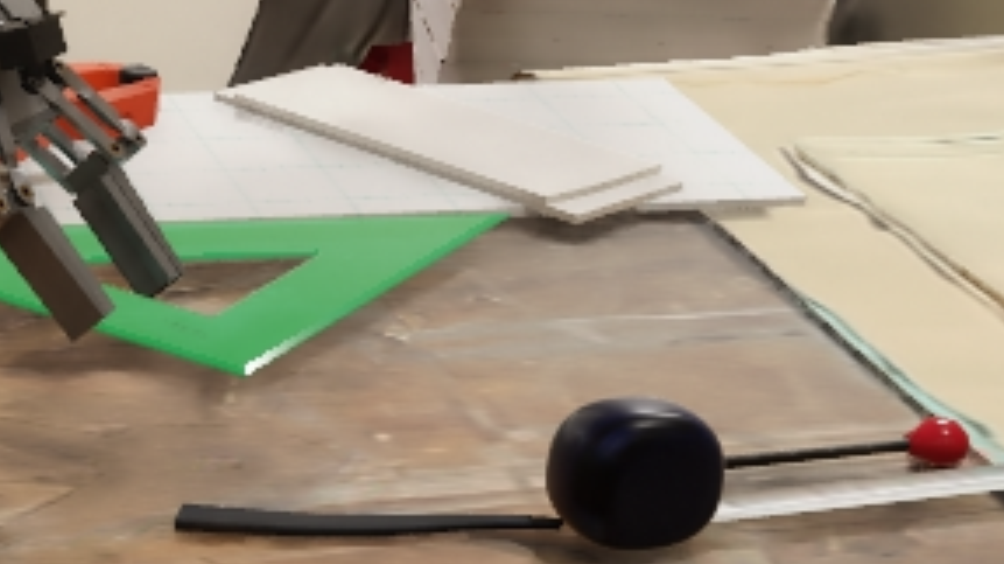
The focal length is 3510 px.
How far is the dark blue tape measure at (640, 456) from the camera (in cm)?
135.4
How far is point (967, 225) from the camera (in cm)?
170.5
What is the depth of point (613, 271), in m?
1.659
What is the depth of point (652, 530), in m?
1.350
